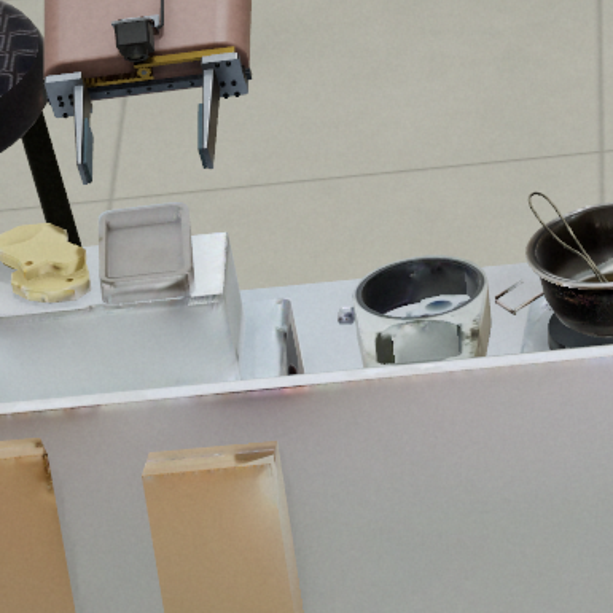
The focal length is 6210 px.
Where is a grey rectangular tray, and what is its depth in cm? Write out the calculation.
Position in the image: (160, 269)
Opposite edges: (98, 258), (192, 247)
Apparent size = √((192 − 98)² + (258 − 247)²) = 95 px
True size ≈ 6.4 cm
Depth = focal length × true size / apparent size = 6210 × 6.4 / 95 = 418.4 cm
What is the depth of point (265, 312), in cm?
436.2
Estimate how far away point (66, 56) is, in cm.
435.4
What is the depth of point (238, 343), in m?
4.29
